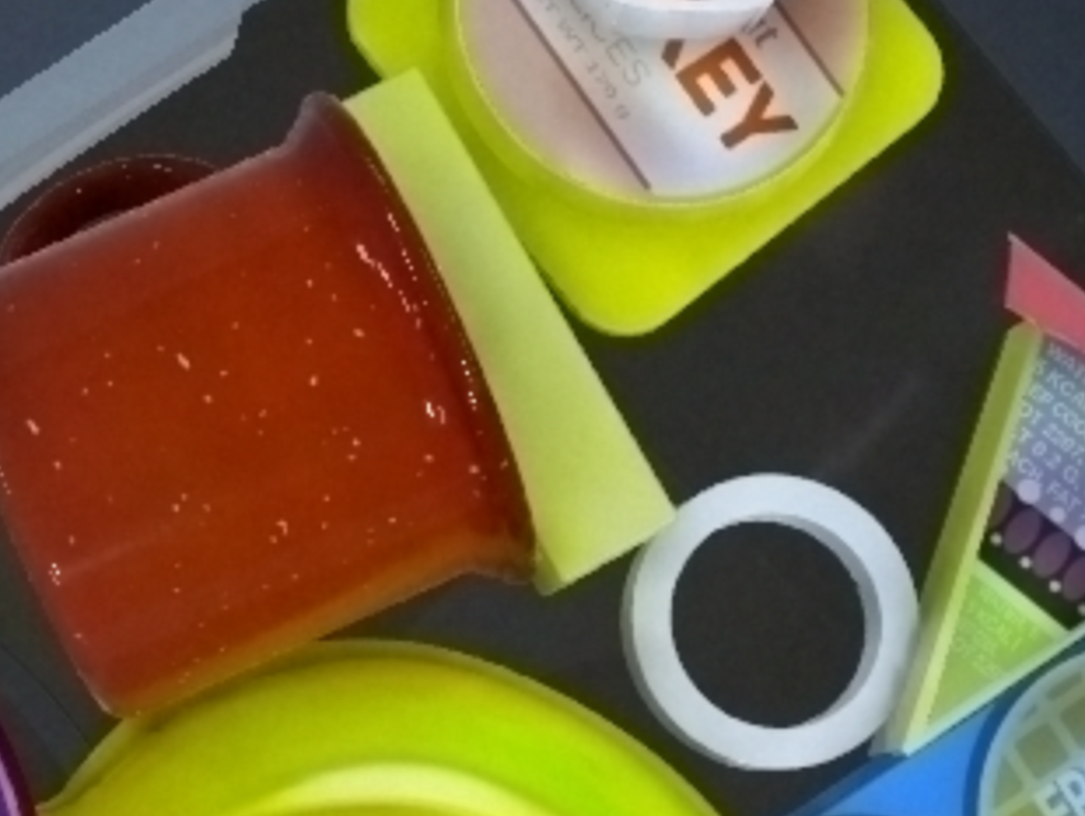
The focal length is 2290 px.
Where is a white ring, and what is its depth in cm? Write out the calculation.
Location: (729, 740)
Edges: (668, 728), (874, 522)
Apparent size = sqrt((874 - 668)**2 + (728 - 522)**2) = 291 px
Physical size ~ 5.7 cm
Distance from the camera = focal length * physical size / apparent size = 2290 * 5.7 / 291 = 44.9 cm
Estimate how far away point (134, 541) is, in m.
0.359
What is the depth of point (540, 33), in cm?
44.4
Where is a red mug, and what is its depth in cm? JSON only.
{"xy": [250, 362], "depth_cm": 35.9}
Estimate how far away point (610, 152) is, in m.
0.442
